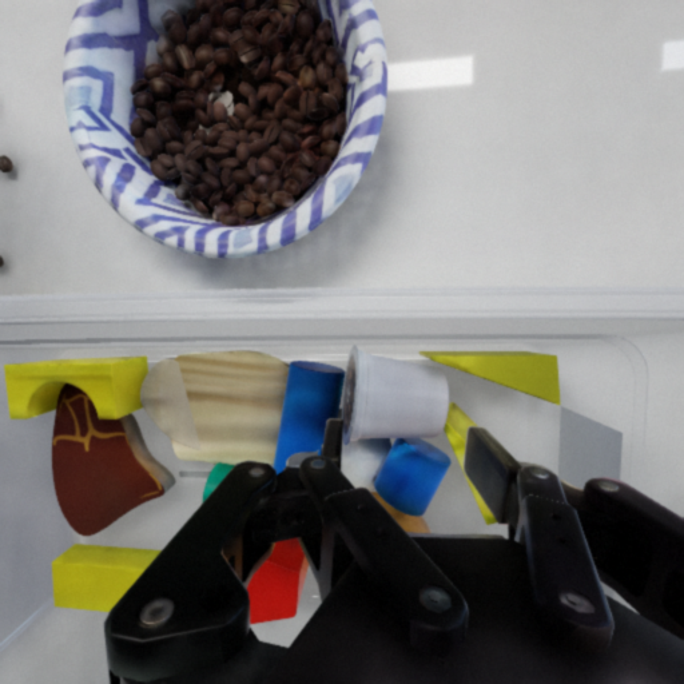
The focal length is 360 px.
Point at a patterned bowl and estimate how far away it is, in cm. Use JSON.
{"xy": [115, 115], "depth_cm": 18.2}
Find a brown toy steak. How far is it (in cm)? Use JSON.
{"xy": [110, 480], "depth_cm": 21.0}
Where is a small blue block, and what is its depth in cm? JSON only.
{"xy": [418, 461], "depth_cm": 17.9}
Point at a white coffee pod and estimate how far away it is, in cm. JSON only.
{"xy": [389, 405], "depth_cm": 16.3}
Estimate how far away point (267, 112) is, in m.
0.191
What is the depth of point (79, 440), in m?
0.209
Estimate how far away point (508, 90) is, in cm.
18.8
